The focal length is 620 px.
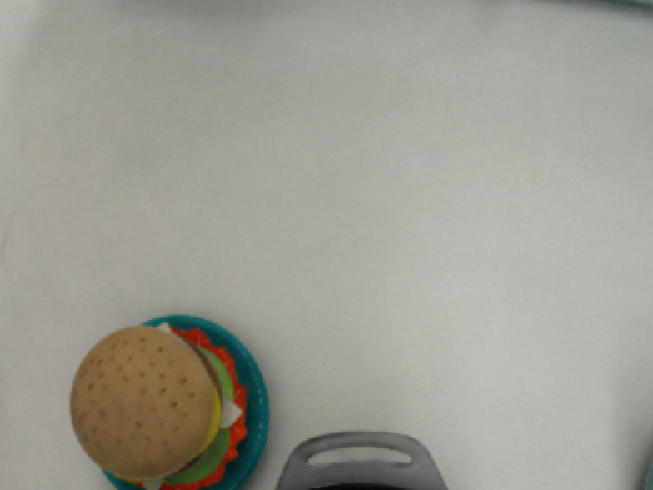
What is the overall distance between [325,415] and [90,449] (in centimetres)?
11.3

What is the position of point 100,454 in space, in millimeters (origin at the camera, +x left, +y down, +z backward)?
(95, 84, -234)

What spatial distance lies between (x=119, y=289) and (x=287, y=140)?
12.5 cm

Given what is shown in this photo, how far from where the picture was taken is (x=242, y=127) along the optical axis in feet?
1.162

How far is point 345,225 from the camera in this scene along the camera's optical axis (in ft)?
1.061

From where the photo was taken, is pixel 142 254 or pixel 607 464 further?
pixel 142 254

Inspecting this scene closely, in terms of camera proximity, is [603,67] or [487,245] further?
[603,67]

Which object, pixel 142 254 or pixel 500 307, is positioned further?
pixel 142 254

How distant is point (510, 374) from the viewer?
0.284 metres

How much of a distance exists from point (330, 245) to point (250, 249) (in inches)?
1.69

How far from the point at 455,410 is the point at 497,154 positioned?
5.50 inches

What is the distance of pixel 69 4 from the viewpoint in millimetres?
419

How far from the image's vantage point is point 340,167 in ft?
1.101

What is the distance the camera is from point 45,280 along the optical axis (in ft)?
1.118

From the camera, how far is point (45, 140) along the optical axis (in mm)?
376

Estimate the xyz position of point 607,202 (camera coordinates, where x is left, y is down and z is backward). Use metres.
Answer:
(-0.150, -0.024, -0.306)

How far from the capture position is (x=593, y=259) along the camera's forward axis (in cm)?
29.7
